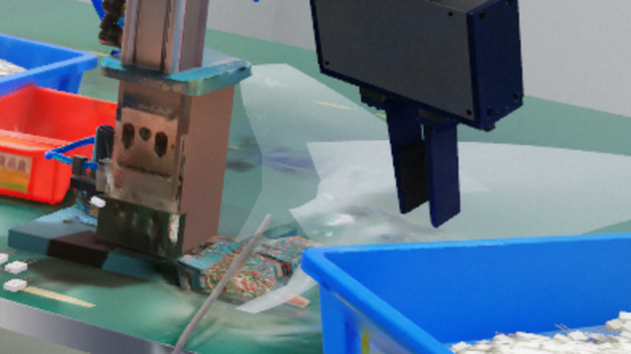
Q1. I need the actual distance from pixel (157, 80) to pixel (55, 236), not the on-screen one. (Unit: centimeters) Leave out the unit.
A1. 16.9

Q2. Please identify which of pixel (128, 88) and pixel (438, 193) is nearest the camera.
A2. pixel (438, 193)

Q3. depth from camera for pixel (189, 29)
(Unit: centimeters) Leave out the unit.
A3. 114.7

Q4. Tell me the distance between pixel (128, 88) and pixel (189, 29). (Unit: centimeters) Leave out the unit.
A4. 7.0

